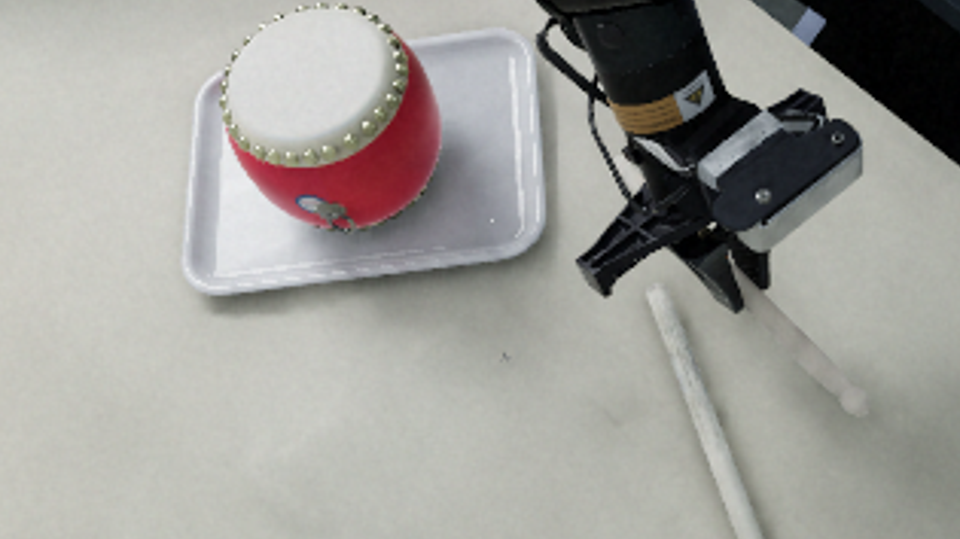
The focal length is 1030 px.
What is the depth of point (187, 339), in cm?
72.1
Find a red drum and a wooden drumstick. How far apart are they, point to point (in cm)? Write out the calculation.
Red drum: pixel (345, 80), depth ~ 64.8 cm
Wooden drumstick: pixel (818, 357), depth ~ 59.8 cm
Offset in the image plane ~ 33.5 cm
Depth offset = 64.8 - 59.8 = 5.0 cm
Distance = sqrt(offset in the image plane**2 + depth offset**2) = sqrt(33.5**2 + 5.0**2) = 33.9 cm
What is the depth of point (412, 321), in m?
0.71
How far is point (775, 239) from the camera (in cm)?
49.7
